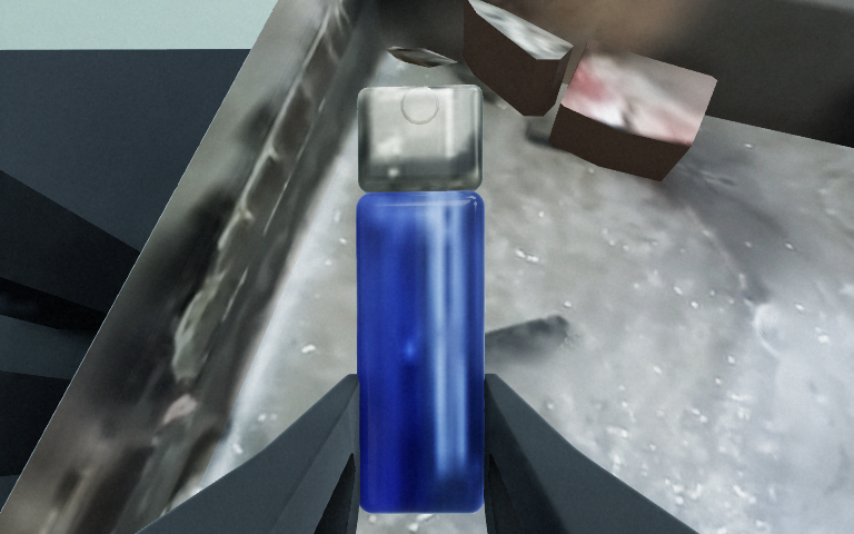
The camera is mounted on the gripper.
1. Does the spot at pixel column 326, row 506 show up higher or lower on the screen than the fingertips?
lower
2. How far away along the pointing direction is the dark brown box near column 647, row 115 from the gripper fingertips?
0.111 m
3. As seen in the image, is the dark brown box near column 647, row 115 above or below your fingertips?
above
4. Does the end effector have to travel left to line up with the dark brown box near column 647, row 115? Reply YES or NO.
NO
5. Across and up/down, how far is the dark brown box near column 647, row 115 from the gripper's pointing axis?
0.085 m to the right / 0.042 m up
